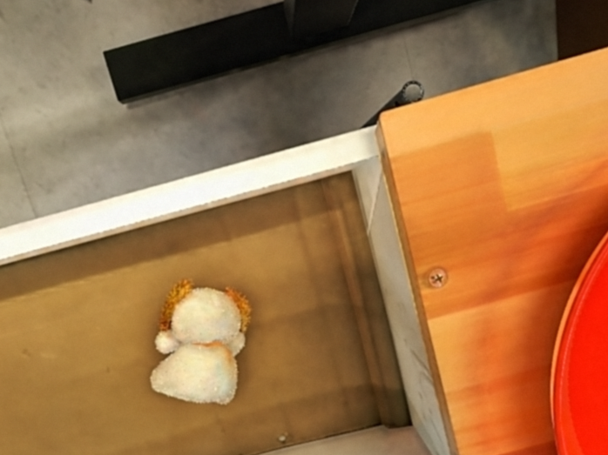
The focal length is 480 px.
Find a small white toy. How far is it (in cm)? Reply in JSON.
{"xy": [200, 337], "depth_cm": 23.5}
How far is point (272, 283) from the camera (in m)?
0.264
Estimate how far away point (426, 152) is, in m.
0.166
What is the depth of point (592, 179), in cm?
16.8
